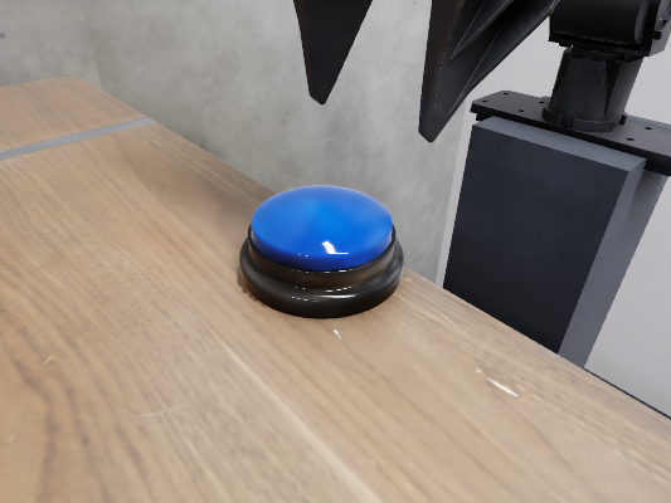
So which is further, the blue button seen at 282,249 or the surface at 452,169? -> The surface at 452,169.
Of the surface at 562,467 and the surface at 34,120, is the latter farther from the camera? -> Yep.
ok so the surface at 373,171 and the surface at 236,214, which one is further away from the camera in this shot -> The surface at 373,171.
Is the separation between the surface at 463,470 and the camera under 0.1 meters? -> Nope.
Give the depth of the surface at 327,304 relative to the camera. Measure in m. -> 0.228 meters.
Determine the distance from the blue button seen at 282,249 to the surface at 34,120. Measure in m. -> 0.379 meters.
